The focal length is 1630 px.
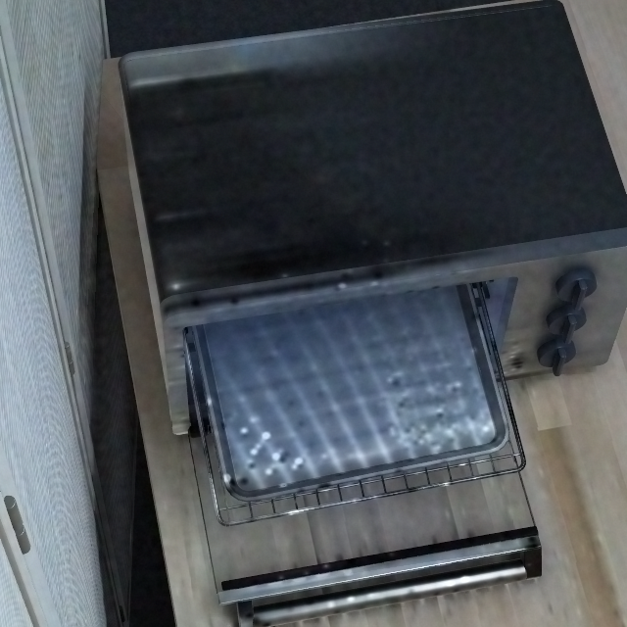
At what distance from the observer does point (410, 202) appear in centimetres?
138.8

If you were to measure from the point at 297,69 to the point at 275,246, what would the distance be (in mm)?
182

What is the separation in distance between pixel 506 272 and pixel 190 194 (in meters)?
0.275

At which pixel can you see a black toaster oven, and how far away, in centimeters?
(500, 89), 144.8 centimeters

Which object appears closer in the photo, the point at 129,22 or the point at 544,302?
the point at 544,302

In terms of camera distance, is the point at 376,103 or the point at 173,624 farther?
the point at 173,624

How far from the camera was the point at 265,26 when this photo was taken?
2.711 m

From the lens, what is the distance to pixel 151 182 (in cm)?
138.4

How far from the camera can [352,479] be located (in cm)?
139.0

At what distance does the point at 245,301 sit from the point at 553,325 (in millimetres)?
292

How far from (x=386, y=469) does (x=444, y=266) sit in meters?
0.182

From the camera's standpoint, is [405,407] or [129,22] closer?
[405,407]

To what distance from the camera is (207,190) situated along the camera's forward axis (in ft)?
4.535

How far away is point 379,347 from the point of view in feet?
4.734

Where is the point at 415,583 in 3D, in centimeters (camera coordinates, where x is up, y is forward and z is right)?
(-23.8, 144.2, 9.0)

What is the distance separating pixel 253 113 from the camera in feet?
4.663

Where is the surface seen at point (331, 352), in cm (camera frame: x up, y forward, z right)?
(-3.4, 143.8, 1.6)

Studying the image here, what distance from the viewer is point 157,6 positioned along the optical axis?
272.1 cm
